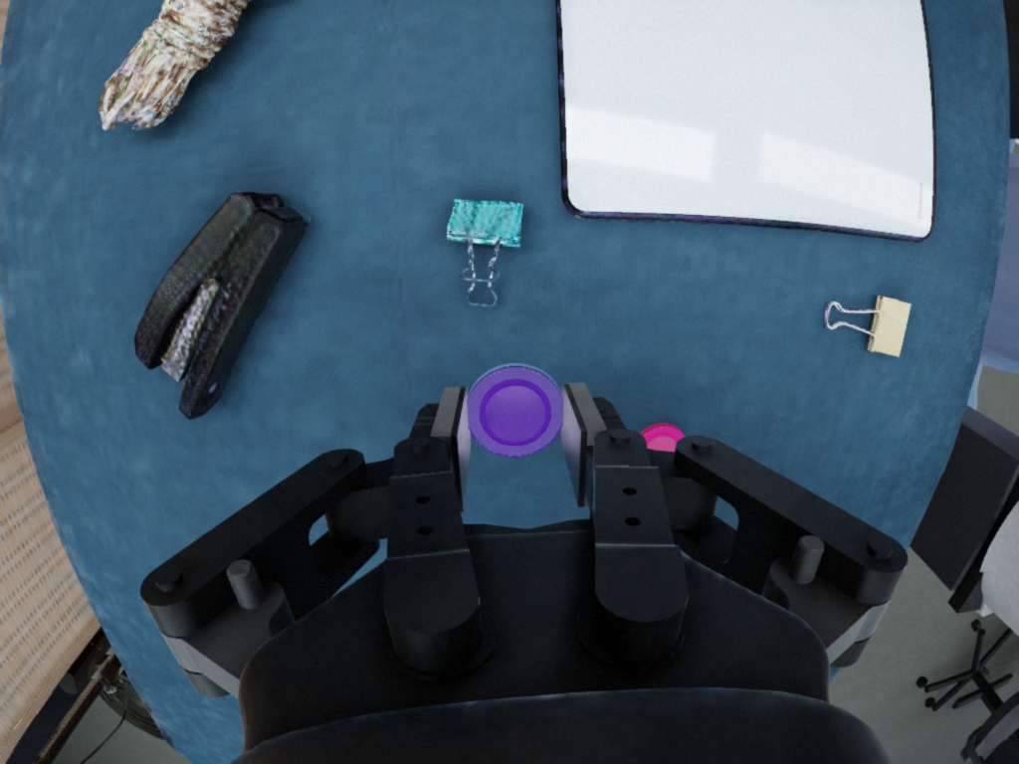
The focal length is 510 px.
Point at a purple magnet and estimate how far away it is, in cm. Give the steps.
Position in the image: (509, 405)
Edge pixels: (467, 410), (562, 410)
Apparent size = 562 − 467 = 95 px
Actual size ≈ 2.9 cm
Depth = focal length × actual size / apparent size = 510 × 2.9 / 95 = 15.6 cm
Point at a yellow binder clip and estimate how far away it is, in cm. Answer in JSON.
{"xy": [897, 318], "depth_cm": 23.2}
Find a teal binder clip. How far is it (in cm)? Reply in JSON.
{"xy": [507, 221], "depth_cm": 21.8}
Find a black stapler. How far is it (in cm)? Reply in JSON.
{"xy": [187, 322], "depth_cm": 22.5}
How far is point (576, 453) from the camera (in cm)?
13.0
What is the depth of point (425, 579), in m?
0.062
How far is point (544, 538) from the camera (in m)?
0.083
